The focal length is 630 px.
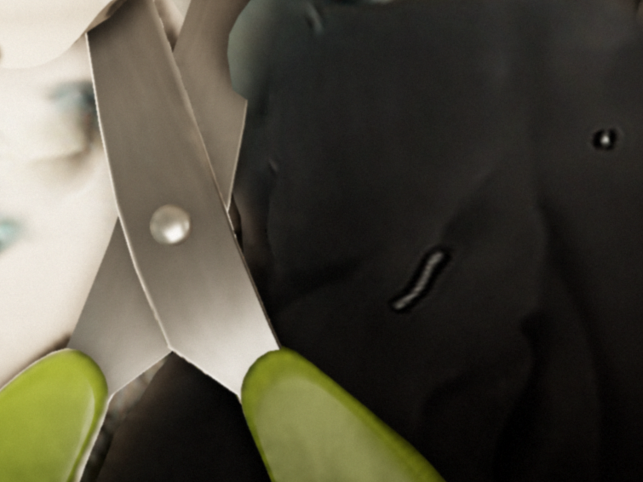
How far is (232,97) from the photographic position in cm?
10.3

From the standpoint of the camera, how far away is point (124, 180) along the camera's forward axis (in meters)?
0.100

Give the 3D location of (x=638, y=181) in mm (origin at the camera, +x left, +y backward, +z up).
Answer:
(-50, -99, 9)

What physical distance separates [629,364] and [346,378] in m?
0.045

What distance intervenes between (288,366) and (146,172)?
0.038 m

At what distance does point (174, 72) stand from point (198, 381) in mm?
51

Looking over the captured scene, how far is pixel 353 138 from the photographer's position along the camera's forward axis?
0.094 metres

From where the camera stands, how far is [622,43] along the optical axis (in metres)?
0.096

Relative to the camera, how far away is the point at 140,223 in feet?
0.328

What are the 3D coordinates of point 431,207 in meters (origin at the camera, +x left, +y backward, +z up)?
(-0.016, -0.094, 0.005)

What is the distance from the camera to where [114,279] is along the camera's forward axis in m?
0.101

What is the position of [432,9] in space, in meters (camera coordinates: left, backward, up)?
(-0.016, -0.091, 0.033)

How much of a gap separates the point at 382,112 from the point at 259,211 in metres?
0.026

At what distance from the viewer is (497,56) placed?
0.095 m

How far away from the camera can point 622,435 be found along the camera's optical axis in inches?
4.06

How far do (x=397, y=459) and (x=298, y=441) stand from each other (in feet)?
0.051

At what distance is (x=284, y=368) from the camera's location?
99mm
